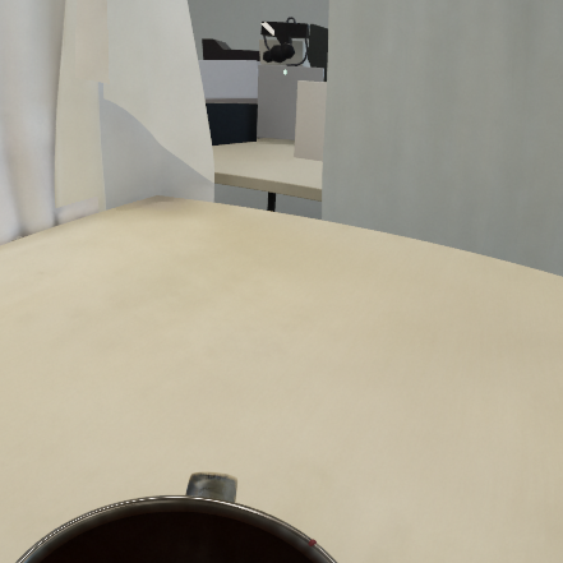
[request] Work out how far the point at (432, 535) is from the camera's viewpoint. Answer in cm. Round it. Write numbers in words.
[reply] twenty centimetres
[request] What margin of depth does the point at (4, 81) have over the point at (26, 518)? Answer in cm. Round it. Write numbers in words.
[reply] thirty-three centimetres
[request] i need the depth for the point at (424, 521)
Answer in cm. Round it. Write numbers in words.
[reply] twenty-one centimetres
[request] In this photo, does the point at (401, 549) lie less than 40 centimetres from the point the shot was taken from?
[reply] yep
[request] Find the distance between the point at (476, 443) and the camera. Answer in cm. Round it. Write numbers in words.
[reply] twenty-seven centimetres
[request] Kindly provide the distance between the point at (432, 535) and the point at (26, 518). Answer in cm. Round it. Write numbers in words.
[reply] nineteen centimetres
